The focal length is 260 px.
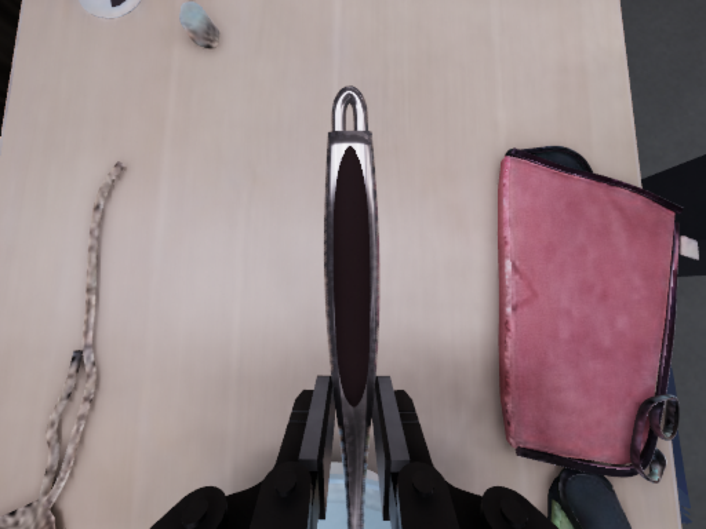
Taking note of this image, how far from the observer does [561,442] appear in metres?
0.241

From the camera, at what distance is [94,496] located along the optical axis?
0.249 meters

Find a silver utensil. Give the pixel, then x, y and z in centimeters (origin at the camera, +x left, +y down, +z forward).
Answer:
(342, 239), at (0.3, -0.8, 8.1)

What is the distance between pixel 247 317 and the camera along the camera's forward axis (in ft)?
0.881

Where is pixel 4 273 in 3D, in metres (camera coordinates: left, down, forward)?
(0.358, 0.009, 0.270)

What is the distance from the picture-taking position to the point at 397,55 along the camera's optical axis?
0.302 meters

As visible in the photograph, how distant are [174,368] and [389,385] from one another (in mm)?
259

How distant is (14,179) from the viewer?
0.922 ft

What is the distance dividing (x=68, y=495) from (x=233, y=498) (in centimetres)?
34.3

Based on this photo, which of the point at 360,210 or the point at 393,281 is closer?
the point at 360,210

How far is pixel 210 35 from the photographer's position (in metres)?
0.290

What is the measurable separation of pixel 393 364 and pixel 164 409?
0.230m

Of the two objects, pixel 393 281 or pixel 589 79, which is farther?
pixel 589 79

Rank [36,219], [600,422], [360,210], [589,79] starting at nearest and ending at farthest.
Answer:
[360,210], [600,422], [36,219], [589,79]

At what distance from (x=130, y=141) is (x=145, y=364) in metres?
0.239

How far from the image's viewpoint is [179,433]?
0.840ft

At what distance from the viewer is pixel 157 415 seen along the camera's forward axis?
0.258 meters

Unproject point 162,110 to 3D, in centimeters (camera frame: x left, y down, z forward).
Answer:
(21.2, -17.0, 29.2)
